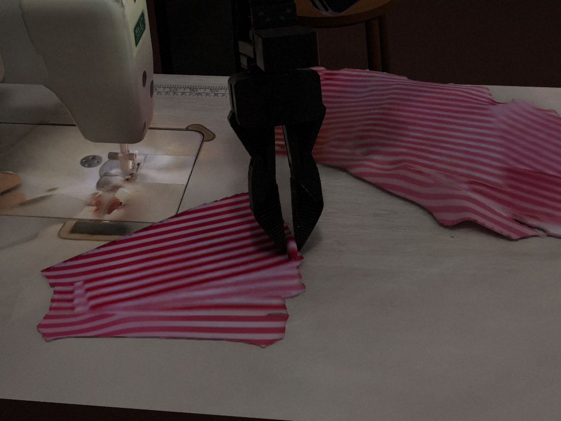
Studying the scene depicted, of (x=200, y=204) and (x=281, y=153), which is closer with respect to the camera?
(x=200, y=204)

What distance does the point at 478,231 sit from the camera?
1005 mm

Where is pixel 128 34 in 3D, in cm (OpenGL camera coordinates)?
(-14.3, 16.6, -95.8)

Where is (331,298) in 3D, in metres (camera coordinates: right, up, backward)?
(0.047, -0.080, -0.932)

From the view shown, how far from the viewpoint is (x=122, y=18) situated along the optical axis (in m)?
0.945

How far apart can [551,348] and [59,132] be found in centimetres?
61.5

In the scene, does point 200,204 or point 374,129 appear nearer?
point 200,204

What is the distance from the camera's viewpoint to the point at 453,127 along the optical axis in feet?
3.714

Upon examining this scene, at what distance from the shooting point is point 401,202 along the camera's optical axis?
41.27 inches

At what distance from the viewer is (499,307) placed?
915 mm

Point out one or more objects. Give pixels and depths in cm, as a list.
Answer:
- sewing machine slide plate (156,168): 111.3 cm

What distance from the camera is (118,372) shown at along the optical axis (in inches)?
34.07

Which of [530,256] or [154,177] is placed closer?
[530,256]

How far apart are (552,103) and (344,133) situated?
0.255m

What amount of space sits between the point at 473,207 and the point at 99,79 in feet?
1.274

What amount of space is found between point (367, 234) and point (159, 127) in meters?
0.310

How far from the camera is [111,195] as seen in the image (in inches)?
42.32

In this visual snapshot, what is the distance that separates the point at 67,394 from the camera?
84.6 cm
